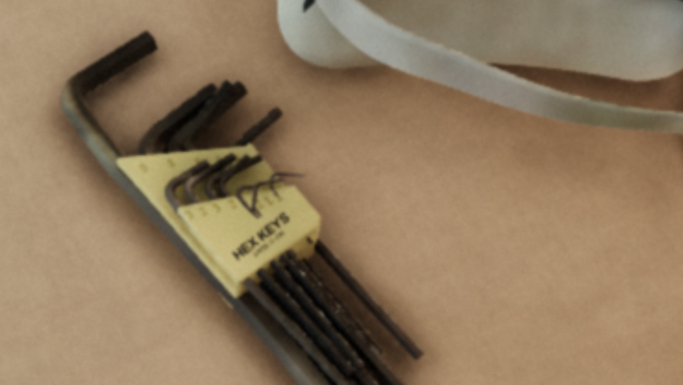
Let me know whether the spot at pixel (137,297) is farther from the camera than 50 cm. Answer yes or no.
yes
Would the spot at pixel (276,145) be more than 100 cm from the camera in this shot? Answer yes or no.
no
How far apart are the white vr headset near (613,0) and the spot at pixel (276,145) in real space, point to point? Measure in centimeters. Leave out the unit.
14.8
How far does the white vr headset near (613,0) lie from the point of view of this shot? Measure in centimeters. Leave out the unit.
67.3
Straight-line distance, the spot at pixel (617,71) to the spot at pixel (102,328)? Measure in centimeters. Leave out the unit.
23.9
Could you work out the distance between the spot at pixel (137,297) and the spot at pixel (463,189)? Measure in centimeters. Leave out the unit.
14.2
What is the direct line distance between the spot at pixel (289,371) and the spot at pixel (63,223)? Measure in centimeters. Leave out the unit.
11.1
